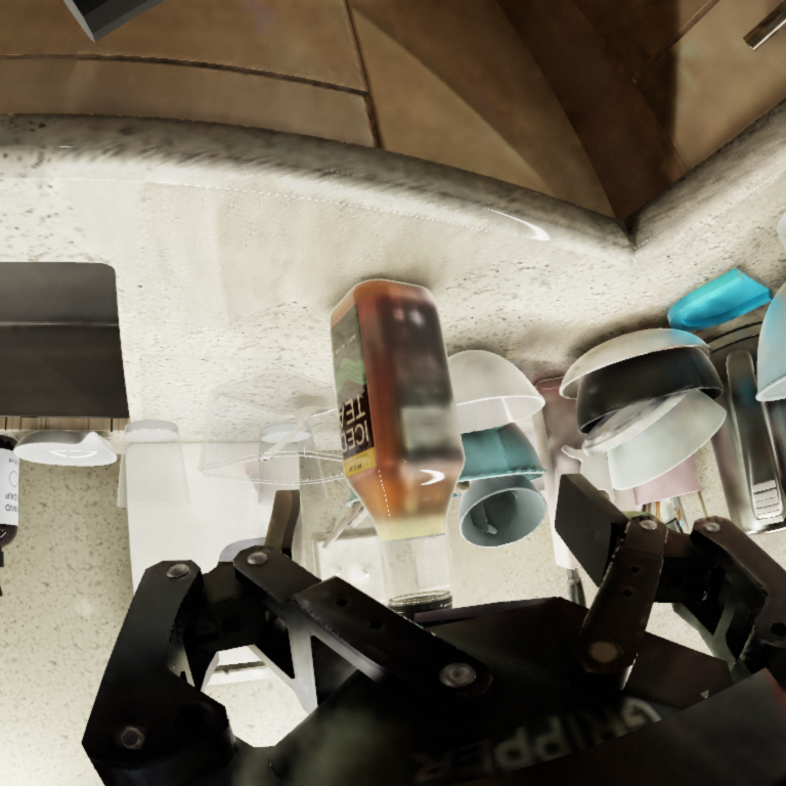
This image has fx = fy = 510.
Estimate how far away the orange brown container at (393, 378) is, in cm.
30.7
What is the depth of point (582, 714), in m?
0.061
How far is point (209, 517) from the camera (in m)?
0.682
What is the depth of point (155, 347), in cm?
37.5
